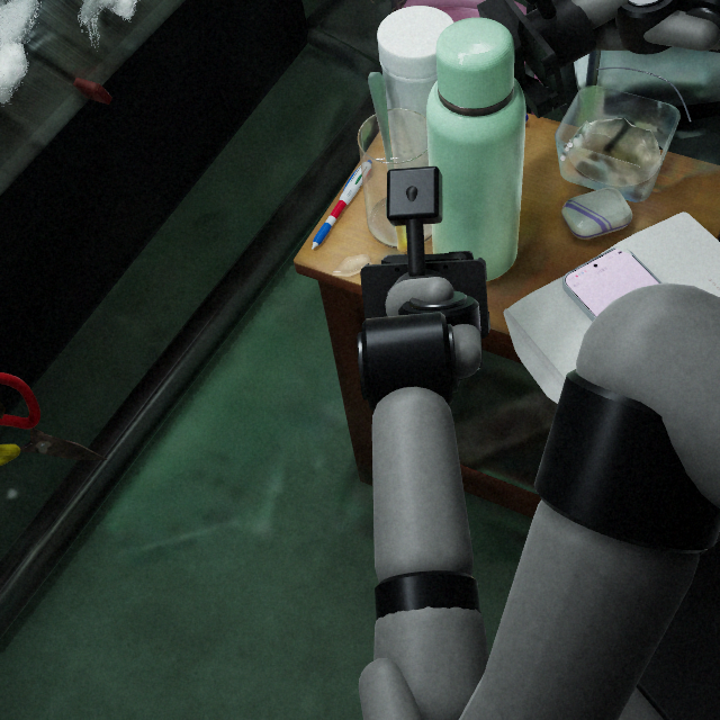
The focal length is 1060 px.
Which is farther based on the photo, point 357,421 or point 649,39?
point 357,421

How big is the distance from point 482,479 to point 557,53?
21.83 inches

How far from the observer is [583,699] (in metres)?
0.499

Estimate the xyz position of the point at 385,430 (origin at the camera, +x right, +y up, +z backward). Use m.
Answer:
(0.016, -0.045, -0.681)

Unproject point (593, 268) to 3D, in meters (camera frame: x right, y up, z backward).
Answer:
(0.217, 0.085, -0.989)

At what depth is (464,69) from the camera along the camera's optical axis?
821 millimetres

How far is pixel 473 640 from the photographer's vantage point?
621 mm

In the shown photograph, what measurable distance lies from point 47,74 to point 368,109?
35.11 inches

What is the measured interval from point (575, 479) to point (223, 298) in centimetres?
111.8

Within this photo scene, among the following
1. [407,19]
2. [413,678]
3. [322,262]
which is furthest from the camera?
[322,262]

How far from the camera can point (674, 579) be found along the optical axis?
18.98 inches

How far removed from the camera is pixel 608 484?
46.9 centimetres

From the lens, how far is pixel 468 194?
91.3 cm

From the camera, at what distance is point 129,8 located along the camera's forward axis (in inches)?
35.96

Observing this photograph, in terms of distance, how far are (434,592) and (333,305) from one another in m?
0.518

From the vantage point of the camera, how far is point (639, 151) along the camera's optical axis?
1.049 meters

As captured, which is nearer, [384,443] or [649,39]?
[384,443]
